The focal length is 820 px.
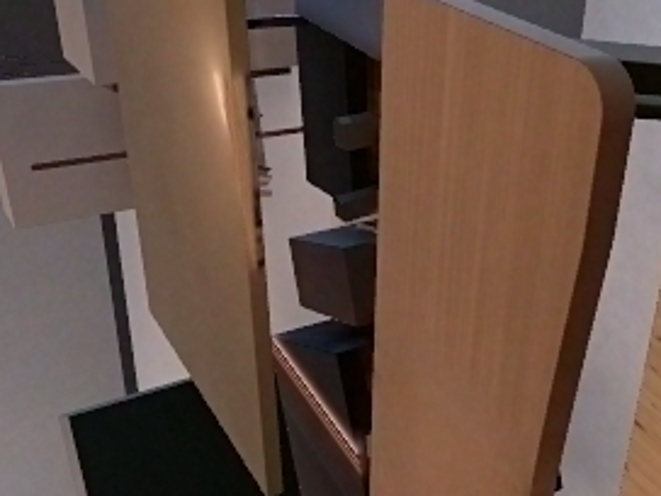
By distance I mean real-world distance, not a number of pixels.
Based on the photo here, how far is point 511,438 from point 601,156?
141mm

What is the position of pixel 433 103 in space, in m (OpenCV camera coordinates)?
(0.044, -0.061, 0.343)

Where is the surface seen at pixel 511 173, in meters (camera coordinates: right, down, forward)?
(0.068, -0.028, 0.301)

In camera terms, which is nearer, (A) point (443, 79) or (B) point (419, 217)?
(A) point (443, 79)

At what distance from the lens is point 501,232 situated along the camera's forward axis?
31.6cm

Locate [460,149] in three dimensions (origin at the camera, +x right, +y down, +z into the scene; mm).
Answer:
(53, -40, 331)

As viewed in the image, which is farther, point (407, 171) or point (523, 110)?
point (407, 171)

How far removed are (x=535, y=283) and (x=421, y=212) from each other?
0.085 metres

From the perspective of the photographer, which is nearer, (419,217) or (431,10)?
(431,10)

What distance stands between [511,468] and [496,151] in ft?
0.452

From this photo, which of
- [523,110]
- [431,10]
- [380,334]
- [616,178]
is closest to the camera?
[616,178]

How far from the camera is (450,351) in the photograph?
1.232 feet

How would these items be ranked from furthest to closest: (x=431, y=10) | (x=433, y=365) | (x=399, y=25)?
(x=433, y=365)
(x=399, y=25)
(x=431, y=10)

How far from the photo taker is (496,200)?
1.031 ft

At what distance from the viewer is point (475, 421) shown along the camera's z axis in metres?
0.368

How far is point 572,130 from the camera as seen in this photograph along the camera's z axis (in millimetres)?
264

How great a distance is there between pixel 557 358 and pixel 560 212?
0.189 feet

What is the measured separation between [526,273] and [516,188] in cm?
3.3

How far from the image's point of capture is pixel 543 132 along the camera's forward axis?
0.278 metres

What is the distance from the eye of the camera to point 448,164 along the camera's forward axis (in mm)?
342

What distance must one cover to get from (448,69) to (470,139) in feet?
0.100

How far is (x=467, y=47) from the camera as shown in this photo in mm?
311

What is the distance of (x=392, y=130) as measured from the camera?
0.382 metres
